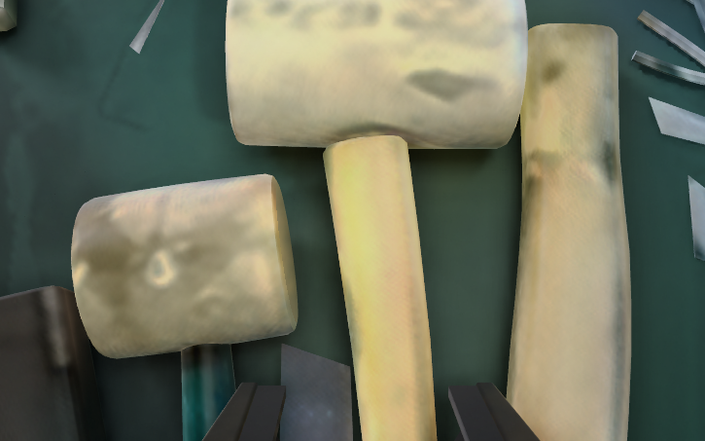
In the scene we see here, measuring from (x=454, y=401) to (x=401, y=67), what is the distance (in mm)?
90

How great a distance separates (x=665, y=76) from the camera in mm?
262

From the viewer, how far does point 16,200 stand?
0.250 m

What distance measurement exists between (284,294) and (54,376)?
7.0 cm

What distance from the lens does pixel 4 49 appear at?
26.2 cm

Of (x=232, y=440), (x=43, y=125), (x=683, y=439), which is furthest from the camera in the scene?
(x=43, y=125)

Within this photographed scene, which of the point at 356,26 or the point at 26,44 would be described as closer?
the point at 356,26

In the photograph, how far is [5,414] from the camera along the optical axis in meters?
0.211

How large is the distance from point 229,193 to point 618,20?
6.01 inches

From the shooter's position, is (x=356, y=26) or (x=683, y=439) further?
(x=683, y=439)

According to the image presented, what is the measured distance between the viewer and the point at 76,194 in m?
0.250

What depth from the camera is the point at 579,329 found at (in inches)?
8.49

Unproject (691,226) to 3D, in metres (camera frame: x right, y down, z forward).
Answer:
(0.111, 0.002, 0.250)

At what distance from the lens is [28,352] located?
0.704ft

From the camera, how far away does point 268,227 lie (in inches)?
7.90

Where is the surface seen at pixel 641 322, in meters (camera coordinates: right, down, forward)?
(0.092, 0.032, 0.243)

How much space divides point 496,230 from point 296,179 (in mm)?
68
